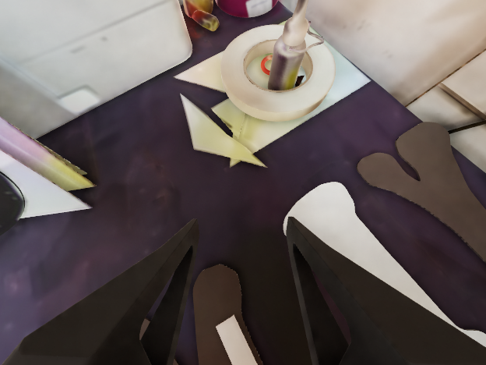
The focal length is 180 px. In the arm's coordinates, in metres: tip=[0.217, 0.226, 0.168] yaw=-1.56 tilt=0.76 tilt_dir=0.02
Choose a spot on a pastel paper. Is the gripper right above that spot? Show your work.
Pastel paper: pixel (230, 118)
Where the gripper would land: (242, 223)
Offset right in the image: about -0.015 m
Offset up in the image: about 0.119 m
Image right, in the arm's axes = (cos(yaw), sin(yaw)) = (cos(-1.56), sin(-1.56)) = (0.011, -1.000)
Image up, in the arm's axes = (-sin(yaw), cos(yaw)) = (1.000, 0.011)
Move = offset right * image right + offset up * image up = -0.015 * (0.011, -1.000) + 0.119 * (1.000, 0.011) = (0.119, 0.016) m
Target = tip + move = (0.217, 0.226) + (0.119, 0.016) = (0.336, 0.242) m
Length of the move = sqrt(0.119^2 + 0.016^2) = 0.120 m
Lined up (within 0.02 m)? 0.120 >= 0.02, so no
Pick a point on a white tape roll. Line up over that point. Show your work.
White tape roll: pixel (248, 100)
Where the gripper would land: (242, 223)
Offset right in the image: about 0.006 m
Offset up in the image: about 0.133 m
Image right, in the arm's axes = (cos(yaw), sin(yaw)) = (cos(-1.56), sin(-1.56)) = (0.011, -1.000)
Image up, in the arm's axes = (-sin(yaw), cos(yaw)) = (1.000, 0.011)
Move = offset right * image right + offset up * image up = 0.006 * (0.011, -1.000) + 0.133 * (1.000, 0.011) = (0.133, -0.005) m
Target = tip + move = (0.217, 0.226) + (0.133, -0.005) = (0.350, 0.221) m
Length of the move = sqrt(0.133^2 + (-0.005)^2) = 0.133 m
Lined up already (within 0.02 m)? 0.133 >= 0.02, so no
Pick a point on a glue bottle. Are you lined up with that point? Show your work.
Glue bottle: pixel (279, 78)
Where the gripper would land: (242, 223)
Offset right in the image: about 0.041 m
Offset up in the image: about 0.151 m
Image right, in the arm's axes = (cos(yaw), sin(yaw)) = (cos(-1.56), sin(-1.56)) = (0.011, -1.000)
Image up, in the arm's axes = (-sin(yaw), cos(yaw)) = (1.000, 0.011)
Move = offset right * image right + offset up * image up = 0.041 * (0.011, -1.000) + 0.151 * (1.000, 0.011) = (0.151, -0.039) m
Target = tip + move = (0.217, 0.226) + (0.151, -0.039) = (0.368, 0.187) m
Length of the move = sqrt(0.151^2 + (-0.039)^2) = 0.156 m
Lined up (within 0.02 m)? 0.156 >= 0.02, so no
